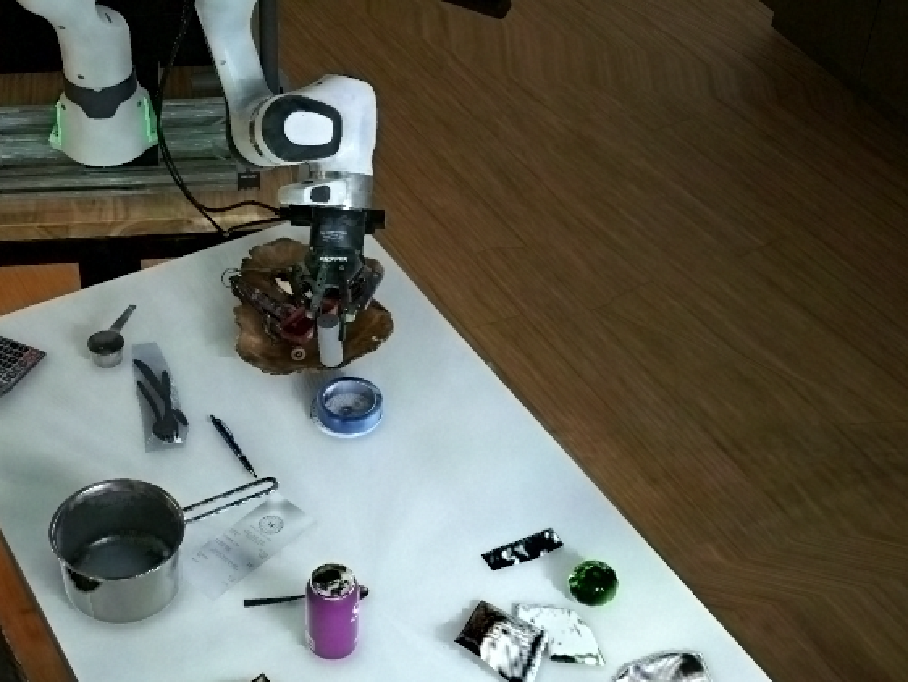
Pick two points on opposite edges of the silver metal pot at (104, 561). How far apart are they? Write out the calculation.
Physical size ≈ 15.2 cm
Opposite edges: (163, 489), (165, 607)
Size in pixels = sqrt((165 - 163)^2 + (607 - 489)^2) = 118 px
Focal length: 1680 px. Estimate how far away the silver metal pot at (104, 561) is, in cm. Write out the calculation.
Distance from the camera = focal length * physical size / size in pixels = 1680 * 15.2 / 118 = 216.4 cm
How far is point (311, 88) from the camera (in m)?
2.26
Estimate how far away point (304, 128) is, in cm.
223.0
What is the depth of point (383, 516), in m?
2.28
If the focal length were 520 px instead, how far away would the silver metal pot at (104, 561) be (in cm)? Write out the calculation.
Distance from the camera = focal length * physical size / size in pixels = 520 * 15.2 / 118 = 67.0 cm
